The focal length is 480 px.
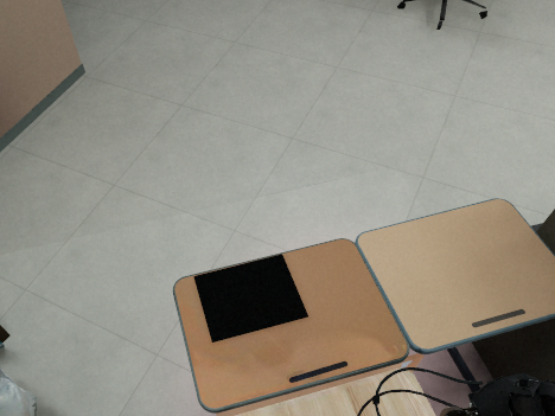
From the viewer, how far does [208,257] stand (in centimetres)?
245.9

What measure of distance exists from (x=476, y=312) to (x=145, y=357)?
54.52 inches

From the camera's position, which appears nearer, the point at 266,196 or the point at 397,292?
the point at 397,292

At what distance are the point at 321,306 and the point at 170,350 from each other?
3.196ft

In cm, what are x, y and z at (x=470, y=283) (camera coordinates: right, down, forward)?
(58.2, 24.0, 154.1)

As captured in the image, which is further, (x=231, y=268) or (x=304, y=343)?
(x=231, y=268)

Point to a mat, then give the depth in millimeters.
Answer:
[276,302], 1456 millimeters

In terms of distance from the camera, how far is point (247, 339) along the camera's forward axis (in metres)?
1.374

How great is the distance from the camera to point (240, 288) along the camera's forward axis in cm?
148.1

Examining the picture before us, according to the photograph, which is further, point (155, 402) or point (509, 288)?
point (155, 402)

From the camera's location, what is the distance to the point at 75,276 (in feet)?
7.681

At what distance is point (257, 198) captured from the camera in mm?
2738

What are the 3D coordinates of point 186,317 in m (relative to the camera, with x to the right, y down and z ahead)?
(-0.279, 0.334, 1.410)

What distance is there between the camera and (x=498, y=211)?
1.736 m

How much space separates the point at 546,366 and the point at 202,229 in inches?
64.48

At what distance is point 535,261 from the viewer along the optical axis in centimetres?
160.8

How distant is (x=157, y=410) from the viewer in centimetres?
193.1

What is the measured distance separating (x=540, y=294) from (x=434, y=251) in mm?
316
